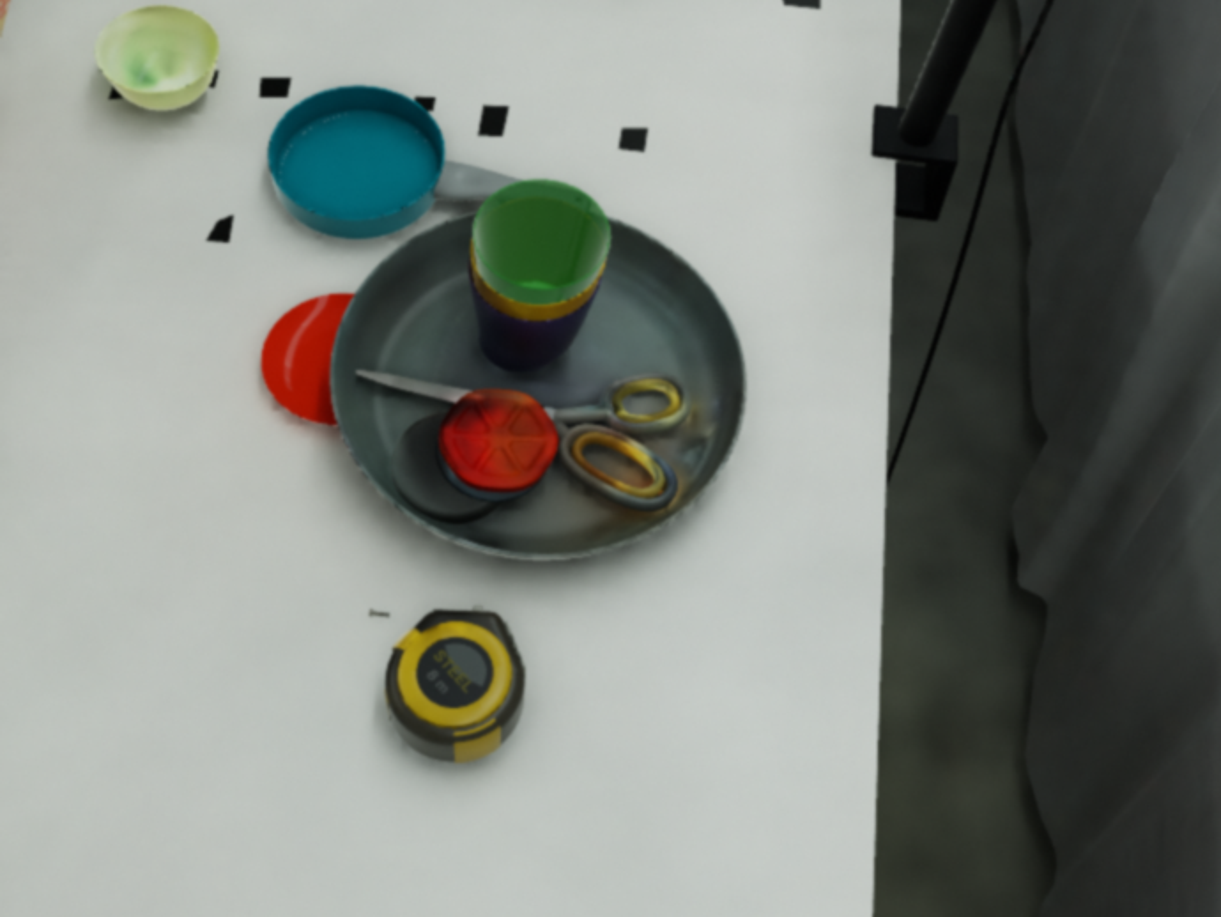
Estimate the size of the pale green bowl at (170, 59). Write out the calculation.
Real span: about 7.8 cm
Edge pixels: (95, 57), (217, 57)
Span in pixels = 217 - 95 = 122 px
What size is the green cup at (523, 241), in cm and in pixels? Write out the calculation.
Real span: about 7.9 cm
Edge pixels: (472, 241), (610, 241)
Span in pixels = 610 - 472 = 138 px
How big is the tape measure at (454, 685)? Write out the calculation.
Real span: about 8.1 cm
Edge pixels: (454, 610), (454, 762)
Span in pixels = 762 - 610 = 152 px
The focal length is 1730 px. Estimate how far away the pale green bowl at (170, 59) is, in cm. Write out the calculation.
Depth = focal length * real span / span in pixels = 1730 * 7.8 / 122 = 110.6 cm
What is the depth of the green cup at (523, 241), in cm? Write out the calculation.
Depth = focal length * real span / span in pixels = 1730 * 7.9 / 138 = 99.0 cm
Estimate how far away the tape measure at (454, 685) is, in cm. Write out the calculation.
Depth = focal length * real span / span in pixels = 1730 * 8.1 / 152 = 92.2 cm
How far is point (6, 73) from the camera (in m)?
1.172
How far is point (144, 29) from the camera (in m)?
1.173
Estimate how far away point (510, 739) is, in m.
0.953
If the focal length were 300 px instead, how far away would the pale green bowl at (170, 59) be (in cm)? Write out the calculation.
Depth = focal length * real span / span in pixels = 300 * 7.8 / 122 = 19.2 cm
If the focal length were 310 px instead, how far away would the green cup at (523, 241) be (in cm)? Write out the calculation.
Depth = focal length * real span / span in pixels = 310 * 7.9 / 138 = 17.7 cm
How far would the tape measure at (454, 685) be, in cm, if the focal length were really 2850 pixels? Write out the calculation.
Depth = focal length * real span / span in pixels = 2850 * 8.1 / 152 = 151.9 cm
